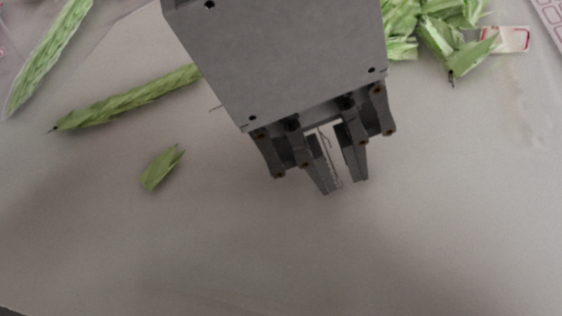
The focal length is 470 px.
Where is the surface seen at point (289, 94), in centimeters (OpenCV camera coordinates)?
(0.5, -3.4, 25.3)

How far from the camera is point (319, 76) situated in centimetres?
24.7

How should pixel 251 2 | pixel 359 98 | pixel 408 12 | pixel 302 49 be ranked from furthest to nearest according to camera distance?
pixel 408 12
pixel 359 98
pixel 302 49
pixel 251 2

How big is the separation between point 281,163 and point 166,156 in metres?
0.168

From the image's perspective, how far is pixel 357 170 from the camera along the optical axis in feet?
1.177

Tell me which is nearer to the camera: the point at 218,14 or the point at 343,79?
the point at 218,14

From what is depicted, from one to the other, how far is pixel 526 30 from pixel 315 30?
27.9 cm

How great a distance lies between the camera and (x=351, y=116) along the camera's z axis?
29.0cm

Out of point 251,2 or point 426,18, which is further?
point 426,18

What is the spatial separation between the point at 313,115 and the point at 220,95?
0.227 ft

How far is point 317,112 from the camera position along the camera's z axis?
0.937ft

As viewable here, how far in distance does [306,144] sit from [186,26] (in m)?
0.144

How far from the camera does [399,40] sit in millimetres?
431

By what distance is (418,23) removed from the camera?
0.445m

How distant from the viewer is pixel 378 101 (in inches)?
11.19

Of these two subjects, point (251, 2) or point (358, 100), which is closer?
point (251, 2)

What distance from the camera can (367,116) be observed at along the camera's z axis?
320 mm

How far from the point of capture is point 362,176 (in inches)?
14.43

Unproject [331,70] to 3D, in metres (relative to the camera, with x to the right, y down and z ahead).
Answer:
(0.026, -0.046, 0.245)

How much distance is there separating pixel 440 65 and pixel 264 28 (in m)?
0.253

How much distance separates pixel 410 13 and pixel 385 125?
0.159 meters

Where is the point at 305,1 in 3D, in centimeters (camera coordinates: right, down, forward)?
(1.1, -6.8, 20.5)

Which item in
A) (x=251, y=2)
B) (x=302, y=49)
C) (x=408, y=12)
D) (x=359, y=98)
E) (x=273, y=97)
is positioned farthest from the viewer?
(x=408, y=12)
